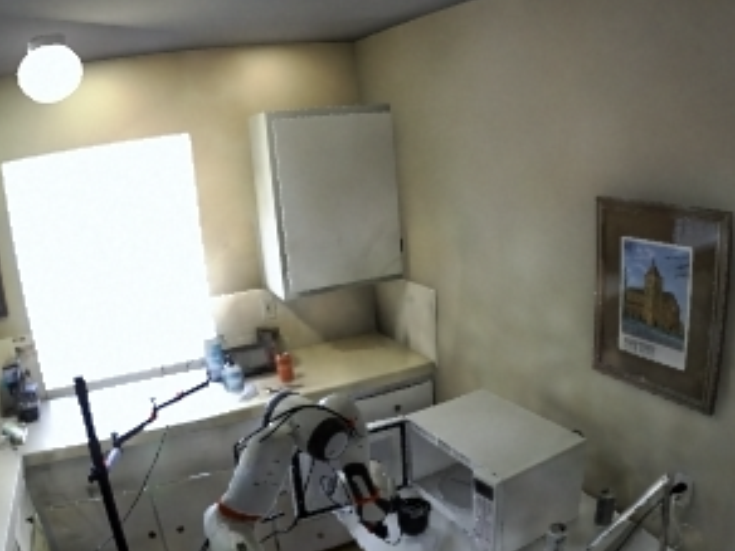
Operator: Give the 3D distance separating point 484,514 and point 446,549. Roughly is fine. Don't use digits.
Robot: twenty-two centimetres
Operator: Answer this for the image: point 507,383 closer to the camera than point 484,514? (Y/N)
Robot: N
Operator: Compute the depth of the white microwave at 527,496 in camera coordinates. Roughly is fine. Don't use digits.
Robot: one hundred sixty-two centimetres
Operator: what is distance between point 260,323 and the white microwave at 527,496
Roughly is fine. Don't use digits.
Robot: one hundred seventy centimetres
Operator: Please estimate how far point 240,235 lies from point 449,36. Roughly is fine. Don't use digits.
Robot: one hundred thirty-four centimetres
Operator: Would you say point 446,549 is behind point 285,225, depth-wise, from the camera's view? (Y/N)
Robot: N
